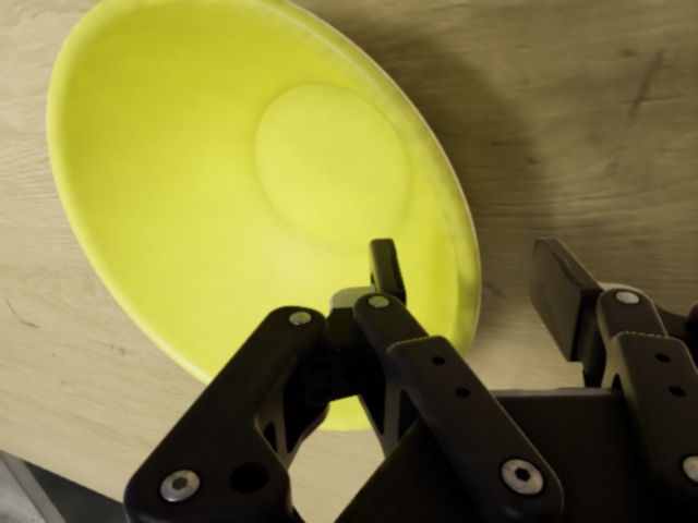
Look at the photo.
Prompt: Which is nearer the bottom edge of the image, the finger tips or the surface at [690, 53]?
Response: The finger tips are closer to the bottom edge than the surface at [690, 53].

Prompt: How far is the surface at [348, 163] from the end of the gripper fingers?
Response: Something like 8.1 centimetres.

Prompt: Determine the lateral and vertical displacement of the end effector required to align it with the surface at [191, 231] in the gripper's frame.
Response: Move 10.9 centimetres left and 2.2 centimetres down.

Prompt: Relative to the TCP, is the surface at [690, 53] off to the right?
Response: Yes.

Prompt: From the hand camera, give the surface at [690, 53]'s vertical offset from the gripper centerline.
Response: Nudge it 6.1 centimetres up.

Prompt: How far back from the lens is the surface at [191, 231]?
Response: Roughly 25.1 centimetres.

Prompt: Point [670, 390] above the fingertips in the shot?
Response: No.

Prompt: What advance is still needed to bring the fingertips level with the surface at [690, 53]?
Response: 1.7 centimetres.

